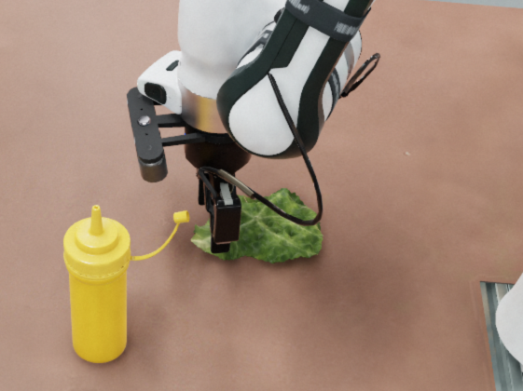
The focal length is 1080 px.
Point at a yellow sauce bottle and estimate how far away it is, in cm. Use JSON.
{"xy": [91, 323], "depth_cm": 110.2}
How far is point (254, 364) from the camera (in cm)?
115.7
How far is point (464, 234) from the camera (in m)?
1.314
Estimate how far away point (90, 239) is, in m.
1.042
